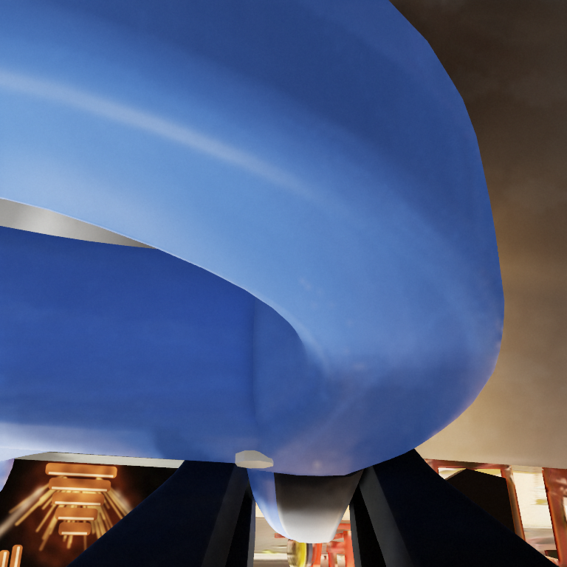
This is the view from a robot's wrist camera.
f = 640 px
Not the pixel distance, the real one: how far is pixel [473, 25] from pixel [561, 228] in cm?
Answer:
6.6 centimetres
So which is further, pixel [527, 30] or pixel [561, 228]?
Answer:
pixel [561, 228]
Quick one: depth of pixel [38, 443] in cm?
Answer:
6.7 centimetres
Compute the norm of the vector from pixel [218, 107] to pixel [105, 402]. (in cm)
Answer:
4.2 centimetres
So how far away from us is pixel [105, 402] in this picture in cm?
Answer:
6.2 centimetres
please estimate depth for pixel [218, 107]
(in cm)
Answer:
2.7 centimetres
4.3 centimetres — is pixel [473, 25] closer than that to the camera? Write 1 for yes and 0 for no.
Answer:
0
